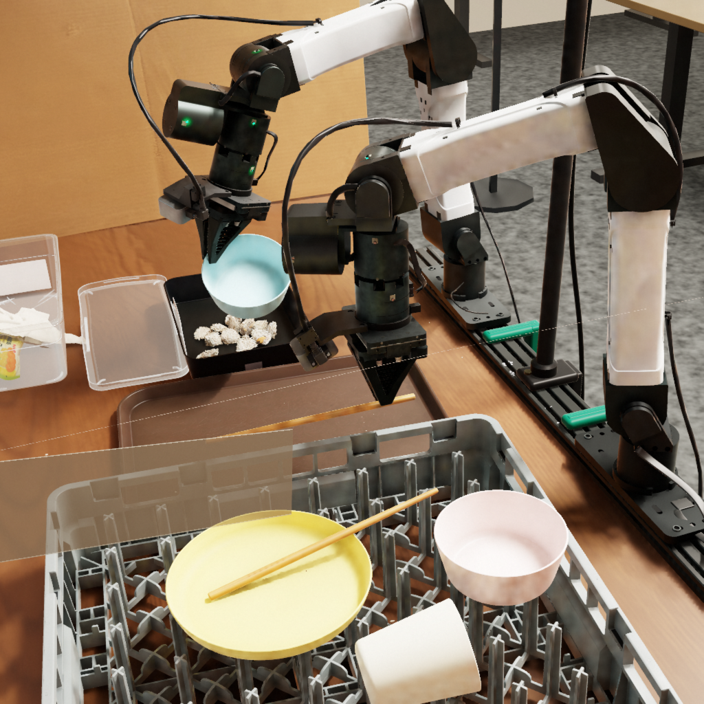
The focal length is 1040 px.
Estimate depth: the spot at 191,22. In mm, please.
1810
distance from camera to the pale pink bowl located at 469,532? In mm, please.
985
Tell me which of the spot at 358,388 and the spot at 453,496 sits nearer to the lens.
spot at 453,496
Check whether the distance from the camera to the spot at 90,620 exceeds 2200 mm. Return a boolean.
false
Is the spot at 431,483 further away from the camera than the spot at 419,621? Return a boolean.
true
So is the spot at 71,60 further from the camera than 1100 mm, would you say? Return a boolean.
true
